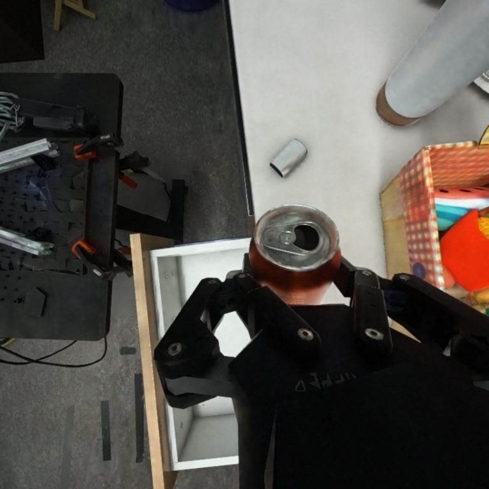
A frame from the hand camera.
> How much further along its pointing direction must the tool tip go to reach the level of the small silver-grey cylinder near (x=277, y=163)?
~14.5 cm.
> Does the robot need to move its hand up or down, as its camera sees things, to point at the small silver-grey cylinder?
Up.
